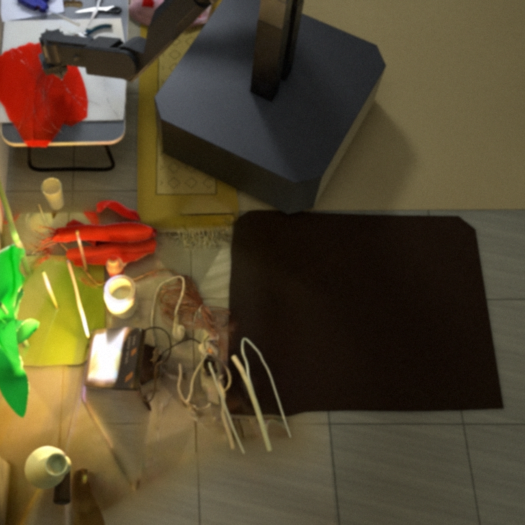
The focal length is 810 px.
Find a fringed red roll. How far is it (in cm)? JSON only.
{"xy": [127, 234], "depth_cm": 260.0}
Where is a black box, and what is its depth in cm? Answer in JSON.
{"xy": [119, 367], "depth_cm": 239.7}
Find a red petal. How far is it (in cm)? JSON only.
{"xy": [14, 78], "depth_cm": 263.2}
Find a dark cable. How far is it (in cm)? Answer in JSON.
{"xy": [155, 357], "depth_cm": 241.2}
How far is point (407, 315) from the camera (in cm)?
255.0
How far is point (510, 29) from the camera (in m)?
2.99
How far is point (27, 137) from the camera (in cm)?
254.0
